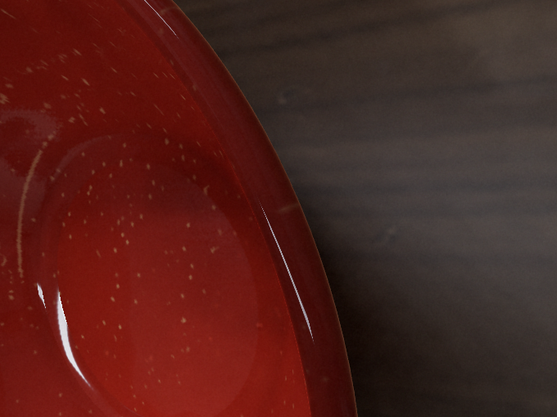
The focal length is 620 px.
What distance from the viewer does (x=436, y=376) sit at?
0.120m

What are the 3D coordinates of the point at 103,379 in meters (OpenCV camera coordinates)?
(-0.047, 0.047, 0.169)

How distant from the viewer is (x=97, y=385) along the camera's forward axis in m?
0.171

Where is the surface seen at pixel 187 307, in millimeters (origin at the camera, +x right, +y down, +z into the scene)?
(-22, 24, 148)

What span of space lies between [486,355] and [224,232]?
0.199 ft

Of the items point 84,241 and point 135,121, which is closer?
point 135,121

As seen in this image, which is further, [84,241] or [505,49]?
[84,241]

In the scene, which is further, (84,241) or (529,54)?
(84,241)

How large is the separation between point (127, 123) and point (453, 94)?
0.251 ft

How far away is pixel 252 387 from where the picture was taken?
141 mm

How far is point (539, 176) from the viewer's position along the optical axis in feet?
0.343

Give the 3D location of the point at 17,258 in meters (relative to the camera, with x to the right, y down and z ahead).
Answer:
(-0.073, 0.014, 0.175)

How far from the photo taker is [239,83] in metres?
0.135

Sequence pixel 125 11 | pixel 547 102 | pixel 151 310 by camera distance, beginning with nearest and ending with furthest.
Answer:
pixel 125 11 → pixel 547 102 → pixel 151 310

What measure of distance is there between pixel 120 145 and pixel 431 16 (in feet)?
0.263

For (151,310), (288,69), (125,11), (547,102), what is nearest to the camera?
(125,11)

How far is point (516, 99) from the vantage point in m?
0.105

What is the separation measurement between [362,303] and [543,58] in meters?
0.058

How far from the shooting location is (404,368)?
4.87 inches

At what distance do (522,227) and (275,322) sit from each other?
55 mm

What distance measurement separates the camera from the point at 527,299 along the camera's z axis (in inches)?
4.28

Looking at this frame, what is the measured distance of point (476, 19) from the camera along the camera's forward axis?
0.106 m

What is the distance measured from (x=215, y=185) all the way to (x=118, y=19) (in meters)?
0.045
